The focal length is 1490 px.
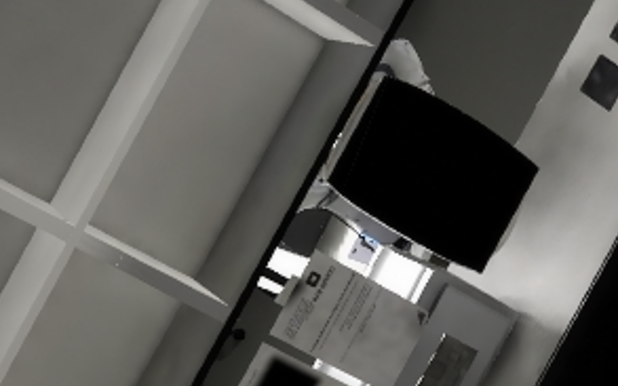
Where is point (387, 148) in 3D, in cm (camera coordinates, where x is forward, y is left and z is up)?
(284.9, -14.9, 8.4)

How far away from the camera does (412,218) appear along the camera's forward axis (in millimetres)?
2892

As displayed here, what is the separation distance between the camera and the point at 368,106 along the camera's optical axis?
2822 millimetres

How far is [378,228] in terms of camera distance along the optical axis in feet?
13.487

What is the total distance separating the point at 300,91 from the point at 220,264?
392mm

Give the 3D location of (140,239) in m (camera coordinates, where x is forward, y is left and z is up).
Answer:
(2.981, 0.338, -0.093)

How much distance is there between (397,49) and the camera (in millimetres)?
3662

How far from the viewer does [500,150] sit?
293.5 centimetres

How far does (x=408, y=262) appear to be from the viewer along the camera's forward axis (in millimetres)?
3215

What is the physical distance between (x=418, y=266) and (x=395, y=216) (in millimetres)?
317

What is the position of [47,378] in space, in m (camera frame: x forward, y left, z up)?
(2.966, 0.525, -0.372)

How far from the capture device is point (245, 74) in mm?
3005

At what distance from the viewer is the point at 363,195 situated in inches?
112.10

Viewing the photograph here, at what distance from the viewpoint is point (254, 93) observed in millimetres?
3018
